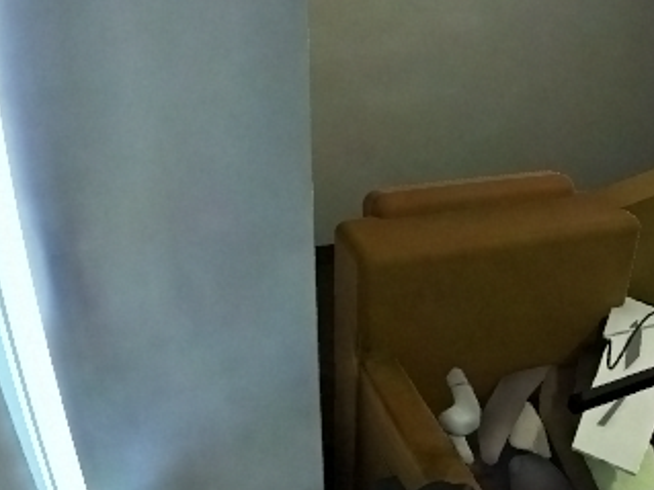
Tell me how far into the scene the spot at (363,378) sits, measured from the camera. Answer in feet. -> Roughly 5.3 feet from the viewpoint.
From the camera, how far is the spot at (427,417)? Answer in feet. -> Somewhere near 4.8 feet.
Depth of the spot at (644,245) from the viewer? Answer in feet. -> Around 5.9 feet.
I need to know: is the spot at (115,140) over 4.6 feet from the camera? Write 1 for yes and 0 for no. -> 0
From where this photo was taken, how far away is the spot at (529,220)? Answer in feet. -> Around 5.4 feet.
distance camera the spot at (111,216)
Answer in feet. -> Roughly 2.7 feet from the viewpoint.
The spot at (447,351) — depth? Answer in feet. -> Close to 5.5 feet.
